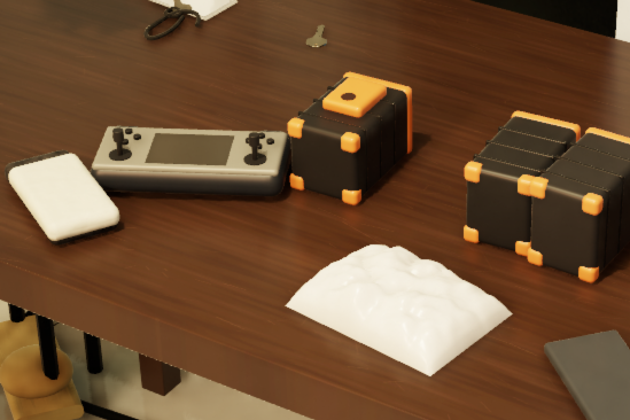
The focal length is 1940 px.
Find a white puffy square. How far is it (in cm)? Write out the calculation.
Position in the image: (389, 284)
Edges: (326, 267), (477, 340)
Apparent size = sqrt((477 - 326)^2 + (340 - 267)^2) = 168 px
True size: about 16.4 cm
Depth = focal length * true size / apparent size = 1940 * 16.4 / 168 = 189.4 cm
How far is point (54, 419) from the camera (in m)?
2.859
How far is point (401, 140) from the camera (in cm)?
203.8
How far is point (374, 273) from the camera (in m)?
1.815
